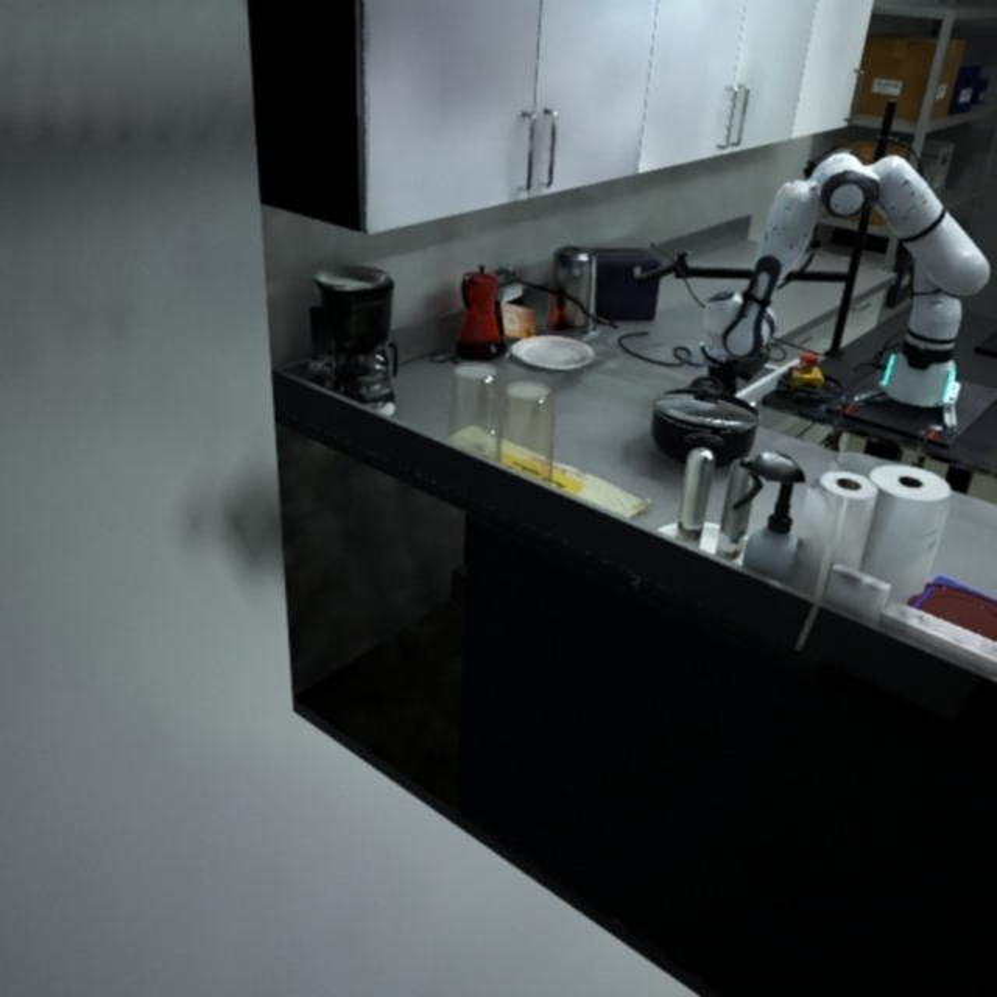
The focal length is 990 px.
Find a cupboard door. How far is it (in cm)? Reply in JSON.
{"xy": [704, 94], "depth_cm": 282.5}
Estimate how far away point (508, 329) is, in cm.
285.4
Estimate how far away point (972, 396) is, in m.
2.586
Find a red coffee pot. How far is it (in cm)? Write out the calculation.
Location: (475, 304)
Endpoints: (478, 271), (478, 345)
Size in pixels = 345 − 271 = 74 px
True size ≈ 19.9 cm
Depth = focal length × true size / size in pixels = 990 × 19.9 / 74 = 266.2 cm
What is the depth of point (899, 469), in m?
1.676
